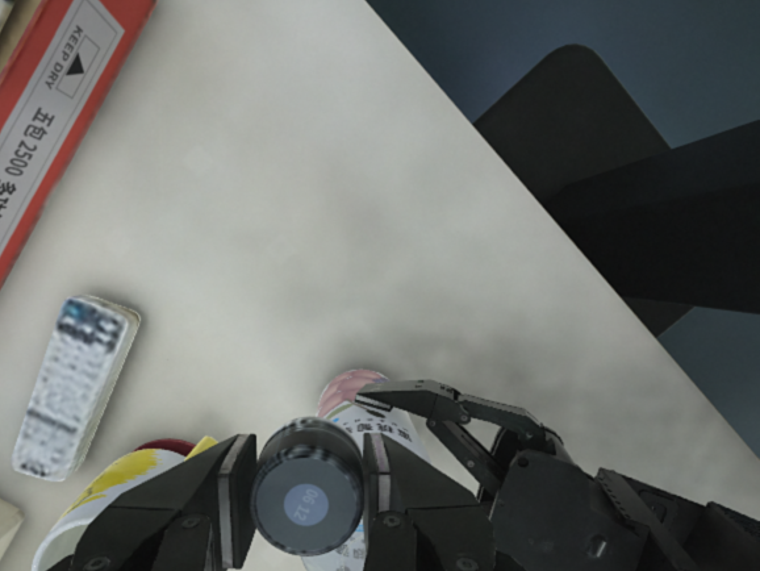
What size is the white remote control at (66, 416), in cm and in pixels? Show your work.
True size ≈ 14.3 cm
Opposite edges: (45, 480), (105, 300)
Size in pixels = √((105 - 45)² + (480 - 300)²) = 190 px
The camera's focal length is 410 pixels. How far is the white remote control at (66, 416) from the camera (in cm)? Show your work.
Depth = focal length · true size / size in pixels = 410 · 14.3 / 190 = 30.9 cm
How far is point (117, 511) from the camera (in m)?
0.077
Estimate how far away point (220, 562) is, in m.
0.101
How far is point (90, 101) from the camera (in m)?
0.283
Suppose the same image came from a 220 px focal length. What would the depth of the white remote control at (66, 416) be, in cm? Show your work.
Depth = focal length · true size / size in pixels = 220 · 14.3 / 190 = 16.6 cm
